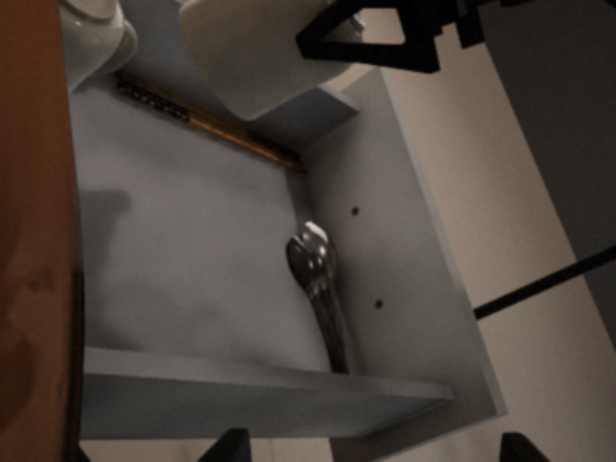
Aligning the TCP with the spot at (81, 138) requires a shift to the left.
Compared with the fingertips, the white mug at (224, 47) sits off to the side by 86 mm to the left.
The left-right offset of the spot at (125, 425) with respect to the end effector is 139 mm to the left.
To line the gripper up with the white mug at (224, 47) in its own frame, it must move 4 mm up.
The spot at (125, 425) appears at a camera distance of 380 mm.
The along-axis distance from the fingertips to the white mug at (224, 47) works out to 306 mm.
